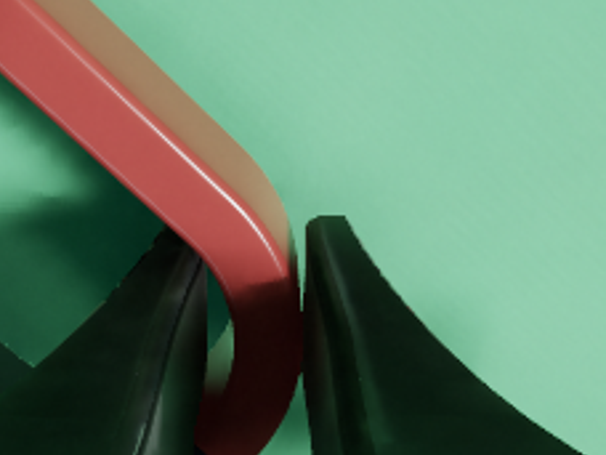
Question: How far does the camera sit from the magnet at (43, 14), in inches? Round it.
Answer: 3

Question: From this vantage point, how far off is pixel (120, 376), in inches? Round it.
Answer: 3

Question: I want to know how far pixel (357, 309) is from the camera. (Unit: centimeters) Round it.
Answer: 9

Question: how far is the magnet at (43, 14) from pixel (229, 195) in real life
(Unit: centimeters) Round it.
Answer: 3

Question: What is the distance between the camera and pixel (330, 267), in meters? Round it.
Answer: 0.10

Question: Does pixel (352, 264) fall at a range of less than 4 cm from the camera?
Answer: Nope.

